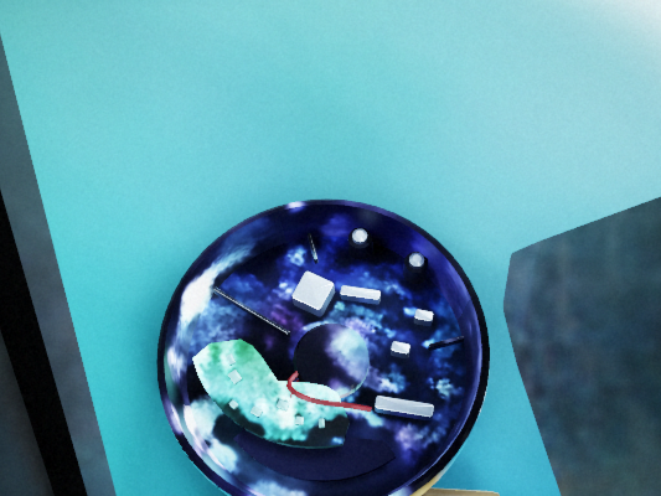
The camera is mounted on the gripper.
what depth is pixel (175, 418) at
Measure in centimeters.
about 13.6 cm
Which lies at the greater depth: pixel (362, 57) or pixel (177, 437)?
pixel (362, 57)
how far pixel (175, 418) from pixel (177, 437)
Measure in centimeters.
about 0.3 cm
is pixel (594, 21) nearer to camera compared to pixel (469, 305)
no
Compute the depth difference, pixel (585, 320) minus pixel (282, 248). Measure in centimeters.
about -6.3 cm
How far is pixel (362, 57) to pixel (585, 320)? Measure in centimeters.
about 9.9 cm
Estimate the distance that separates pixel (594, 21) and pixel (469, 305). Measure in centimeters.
about 7.9 cm
